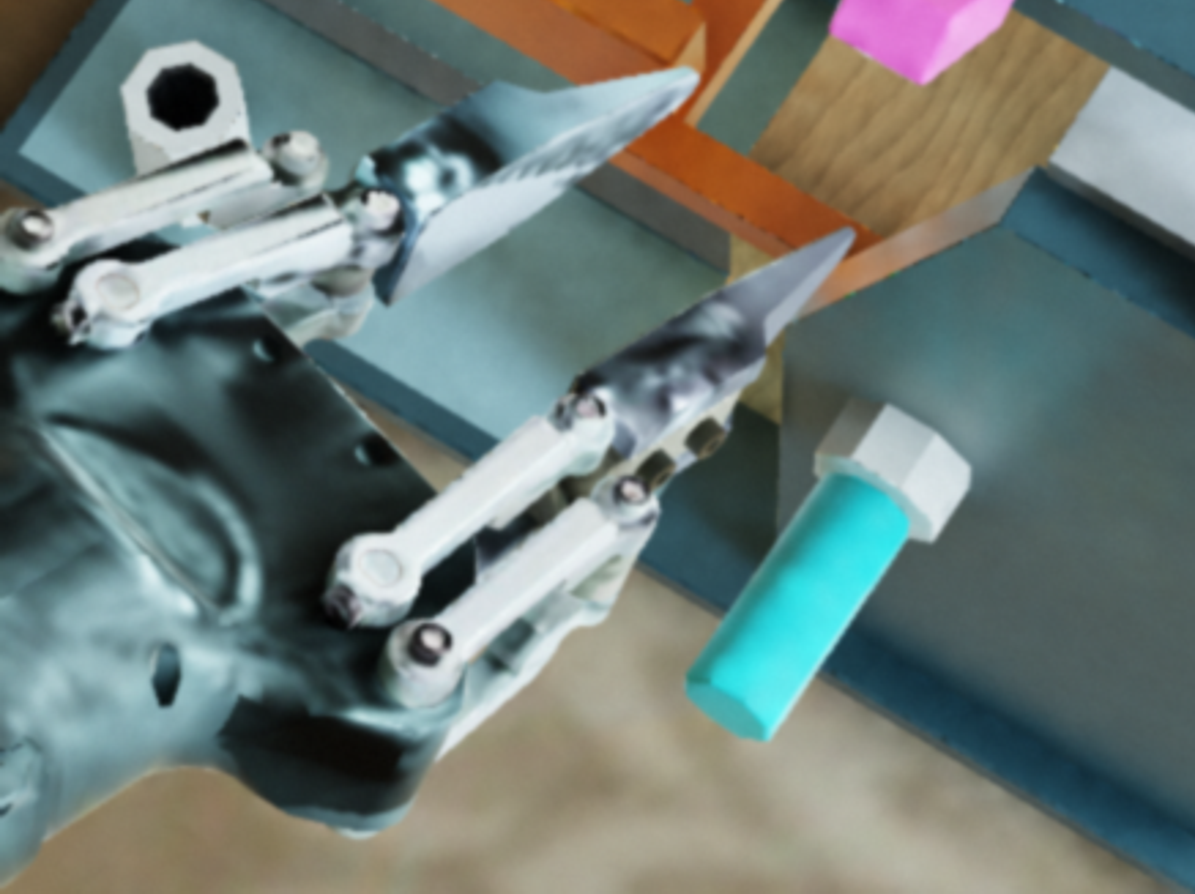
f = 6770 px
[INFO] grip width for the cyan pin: 1.7 cm
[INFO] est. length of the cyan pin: 4.8 cm
